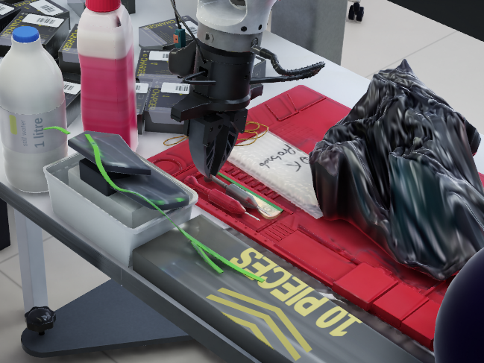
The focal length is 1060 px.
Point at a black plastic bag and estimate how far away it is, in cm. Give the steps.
Location: (397, 129)
Edges: (360, 230), (468, 121)
Apparent size = sqrt((468 - 360)**2 + (230 - 121)**2) = 153 px
Real size ~ 18.5 cm
Distance = focal length * real size / apparent size = 1060 * 18.5 / 153 = 128.2 cm
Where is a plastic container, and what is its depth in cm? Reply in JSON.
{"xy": [98, 228], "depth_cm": 122.6}
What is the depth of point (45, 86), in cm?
123.8
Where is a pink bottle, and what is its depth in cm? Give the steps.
Location: (106, 42)
Edges: (80, 79), (134, 77)
Apparent size = sqrt((134 - 80)**2 + (79 - 77)**2) = 54 px
Real size ~ 7.1 cm
Distance = focal length * real size / apparent size = 1060 * 7.1 / 54 = 139.4 cm
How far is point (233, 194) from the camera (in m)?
1.323
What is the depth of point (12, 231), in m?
2.615
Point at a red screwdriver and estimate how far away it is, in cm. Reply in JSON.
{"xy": [227, 200], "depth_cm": 130.7}
